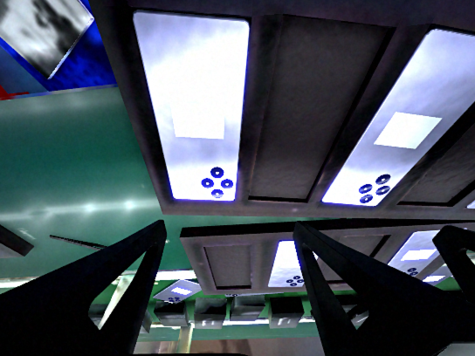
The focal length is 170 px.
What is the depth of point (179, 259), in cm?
35.1
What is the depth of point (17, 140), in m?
0.182
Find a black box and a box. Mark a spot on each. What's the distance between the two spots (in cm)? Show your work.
Black box: pixel (289, 315), depth ≈ 49.1 cm
Box: pixel (252, 310), depth ≈ 49.5 cm
Gap in the image plane ≈ 10.4 cm
Depth gap = 49.5 − 49.1 = 0.4 cm
Total distance = √(gap in the image plane² + depth gap²) = √(10.4² + 0.4²) = 10.4 cm
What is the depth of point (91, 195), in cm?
23.4
